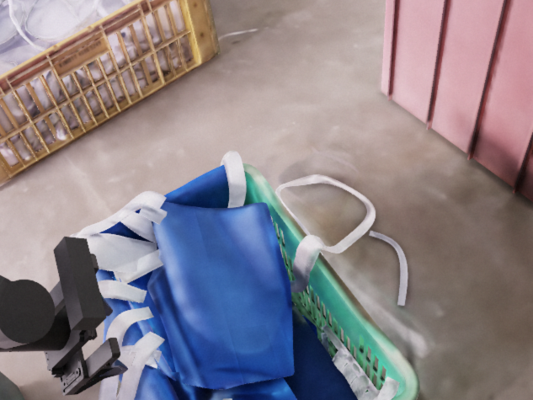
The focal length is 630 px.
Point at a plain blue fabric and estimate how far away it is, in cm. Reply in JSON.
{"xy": [237, 285], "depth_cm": 102.6}
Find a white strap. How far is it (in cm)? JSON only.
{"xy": [350, 241], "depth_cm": 121.7}
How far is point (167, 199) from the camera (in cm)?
109.3
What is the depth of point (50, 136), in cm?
159.0
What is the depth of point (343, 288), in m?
0.955
